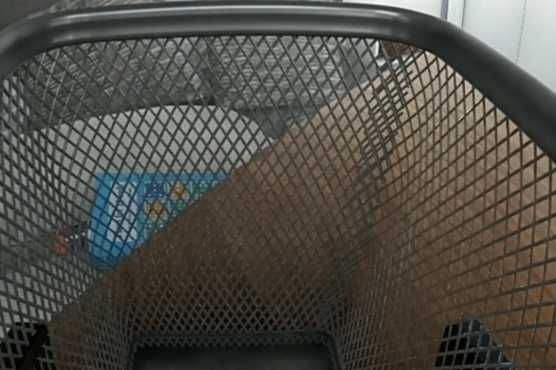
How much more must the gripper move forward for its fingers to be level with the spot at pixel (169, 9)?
15 millimeters.
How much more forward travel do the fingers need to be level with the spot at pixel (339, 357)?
24 millimeters.
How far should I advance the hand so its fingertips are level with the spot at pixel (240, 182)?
132 millimeters.
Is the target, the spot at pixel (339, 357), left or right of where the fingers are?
Right.
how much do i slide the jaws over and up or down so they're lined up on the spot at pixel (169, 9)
Left: 17 millimeters / up: 71 millimeters.
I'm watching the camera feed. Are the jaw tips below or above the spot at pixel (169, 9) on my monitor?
Below.
